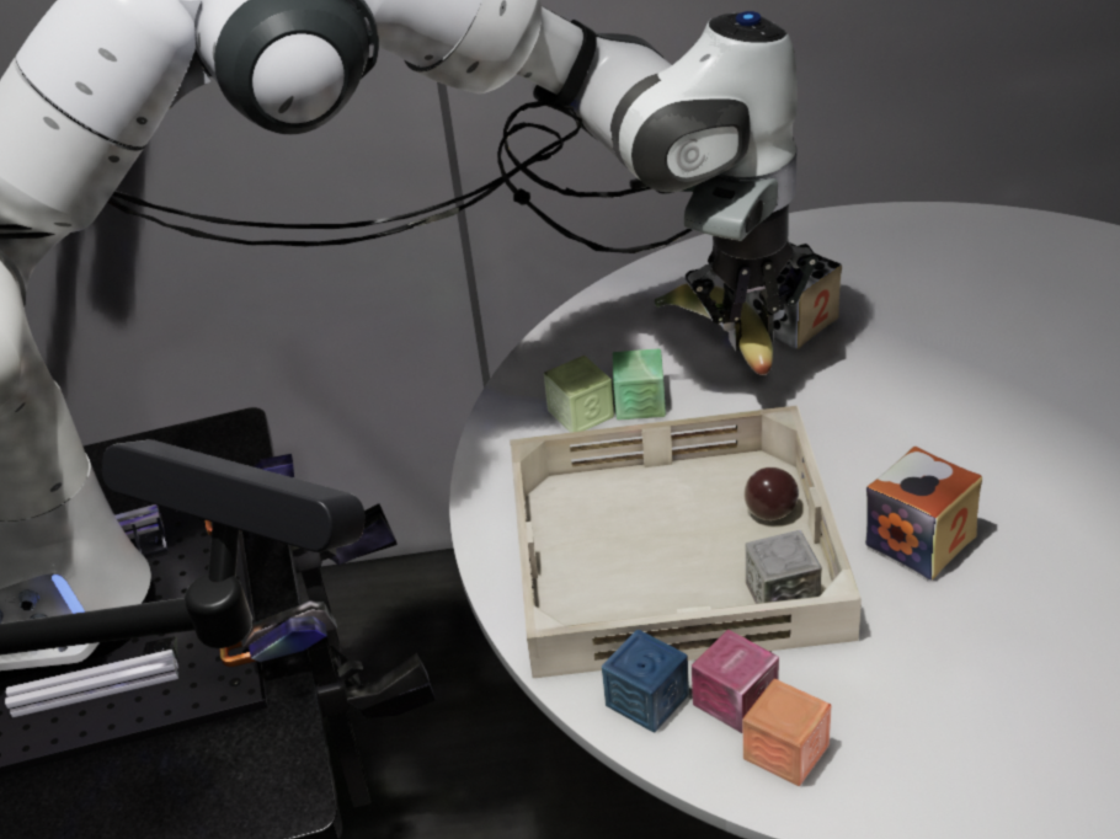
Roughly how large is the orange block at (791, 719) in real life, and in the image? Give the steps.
Physical size ~ 7.3 cm
Opposite edges: (766, 770), (805, 692)
Size in pixels = sqrt((805 - 766)**2 + (770 - 692)**2) = 87 px
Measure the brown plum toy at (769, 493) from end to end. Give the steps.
Physical size ~ 5.3 cm
Opposite edges: (743, 493), (798, 493)
Size in pixels = 798 - 743 = 55 px
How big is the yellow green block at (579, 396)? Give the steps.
Physical size ~ 7.5 cm
Opposite edges: (565, 362), (593, 426)
Size in pixels = sqrt((593 - 565)**2 + (426 - 362)**2) = 70 px
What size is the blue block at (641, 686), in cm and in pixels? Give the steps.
Physical size ~ 7.5 cm
Opposite edges: (624, 717), (666, 643)
Size in pixels = sqrt((666 - 624)**2 + (717 - 643)**2) = 85 px
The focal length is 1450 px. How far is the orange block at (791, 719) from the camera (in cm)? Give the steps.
Depth = focal length * physical size / size in pixels = 1450 * 7.3 / 87 = 121.7 cm
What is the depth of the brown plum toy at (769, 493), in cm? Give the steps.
Depth = focal length * physical size / size in pixels = 1450 * 5.3 / 55 = 139.7 cm
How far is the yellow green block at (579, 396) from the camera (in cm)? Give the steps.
Depth = focal length * physical size / size in pixels = 1450 * 7.5 / 70 = 155.4 cm
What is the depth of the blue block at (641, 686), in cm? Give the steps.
Depth = focal length * physical size / size in pixels = 1450 * 7.5 / 85 = 127.9 cm
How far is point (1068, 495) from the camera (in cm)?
142.1
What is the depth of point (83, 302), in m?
2.128
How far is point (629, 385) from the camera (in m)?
1.545
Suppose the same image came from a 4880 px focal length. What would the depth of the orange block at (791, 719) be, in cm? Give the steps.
Depth = focal length * physical size / size in pixels = 4880 * 7.3 / 87 = 409.5 cm
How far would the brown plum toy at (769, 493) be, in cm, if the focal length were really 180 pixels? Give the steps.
Depth = focal length * physical size / size in pixels = 180 * 5.3 / 55 = 17.3 cm
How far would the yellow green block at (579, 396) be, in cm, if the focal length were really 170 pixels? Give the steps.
Depth = focal length * physical size / size in pixels = 170 * 7.5 / 70 = 18.2 cm
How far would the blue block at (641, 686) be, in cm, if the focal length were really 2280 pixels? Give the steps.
Depth = focal length * physical size / size in pixels = 2280 * 7.5 / 85 = 201.2 cm
